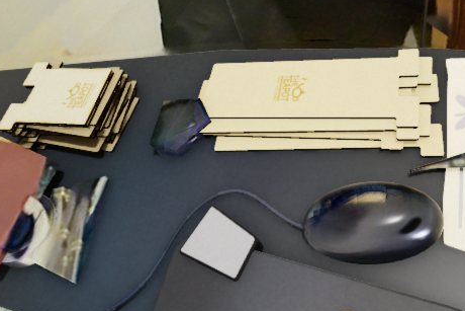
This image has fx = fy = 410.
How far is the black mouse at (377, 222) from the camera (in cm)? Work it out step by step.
True span ≈ 10.8 cm
Endpoints: (303, 222), (443, 222)
Span in the image = 443 - 303 = 140 px
Depth = focal length · true span / span in the image = 410 · 10.8 / 140 = 31.6 cm
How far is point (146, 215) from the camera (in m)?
0.39
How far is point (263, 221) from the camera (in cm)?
36.5
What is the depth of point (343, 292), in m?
0.30
